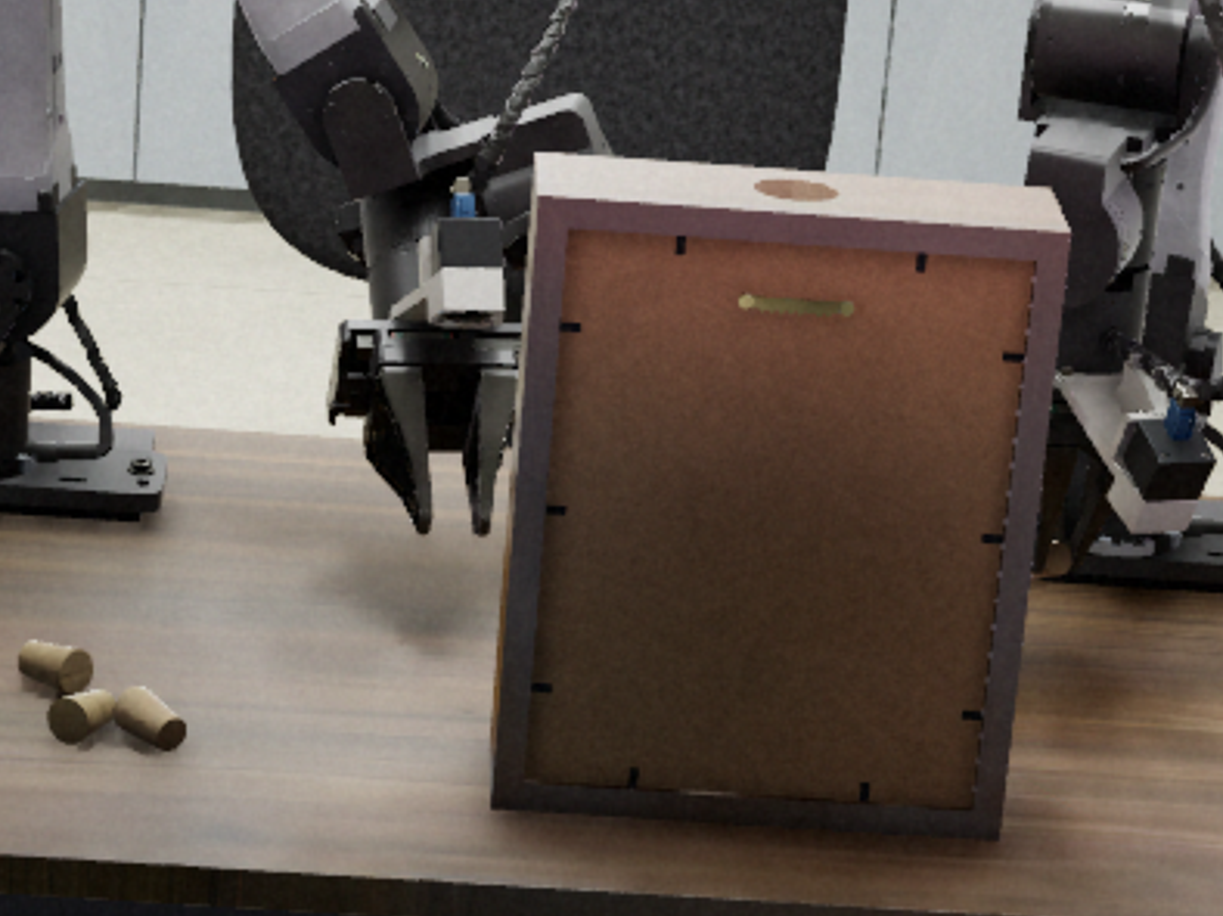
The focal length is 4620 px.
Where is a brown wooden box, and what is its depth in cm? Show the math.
Position in the image: (672, 603)
Opposite edges: (754, 825), (804, 171)
Apparent span = sqrt((804 - 754)^2 + (825 - 171)^2) = 656 px
Real span ≈ 28.1 cm
Depth = focal length * real span / apparent span = 4620 * 28.1 / 656 = 197.9 cm
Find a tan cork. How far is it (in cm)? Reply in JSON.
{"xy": [159, 725], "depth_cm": 200.8}
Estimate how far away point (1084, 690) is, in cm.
218.5
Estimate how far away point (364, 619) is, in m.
2.198
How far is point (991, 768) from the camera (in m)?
1.985
